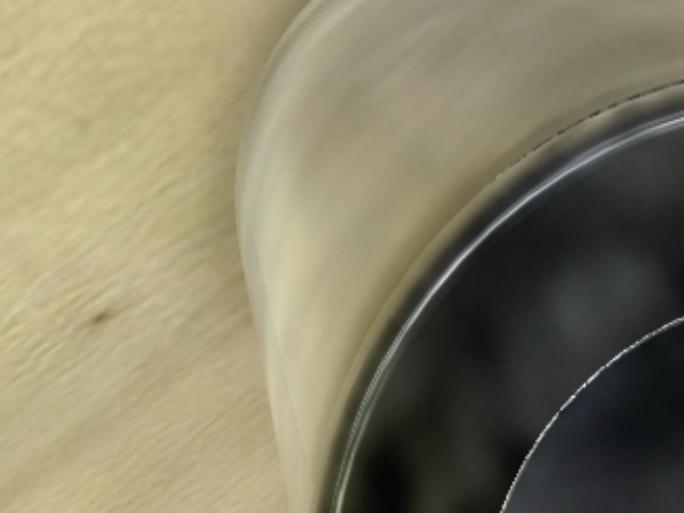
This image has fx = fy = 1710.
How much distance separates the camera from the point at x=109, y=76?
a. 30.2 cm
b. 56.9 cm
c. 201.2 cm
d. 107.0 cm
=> a
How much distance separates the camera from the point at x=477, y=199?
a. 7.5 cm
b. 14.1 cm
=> b
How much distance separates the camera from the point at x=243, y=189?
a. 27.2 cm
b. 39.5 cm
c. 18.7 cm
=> a
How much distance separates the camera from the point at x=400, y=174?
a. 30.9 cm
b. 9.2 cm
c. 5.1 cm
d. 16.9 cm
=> d
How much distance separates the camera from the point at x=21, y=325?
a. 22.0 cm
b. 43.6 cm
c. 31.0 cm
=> c
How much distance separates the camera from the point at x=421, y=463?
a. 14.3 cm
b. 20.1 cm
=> a
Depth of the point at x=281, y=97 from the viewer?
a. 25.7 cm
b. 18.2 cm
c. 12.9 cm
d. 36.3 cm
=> a
